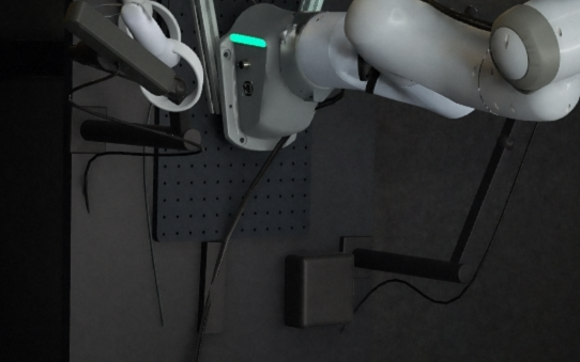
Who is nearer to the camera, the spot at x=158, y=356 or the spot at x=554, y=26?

spot at x=554, y=26

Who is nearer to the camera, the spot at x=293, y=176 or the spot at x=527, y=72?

spot at x=527, y=72

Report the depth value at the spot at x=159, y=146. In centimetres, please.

285

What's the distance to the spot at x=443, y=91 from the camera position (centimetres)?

278

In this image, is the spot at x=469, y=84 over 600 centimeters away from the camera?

nope

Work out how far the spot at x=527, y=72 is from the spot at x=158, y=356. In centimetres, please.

85

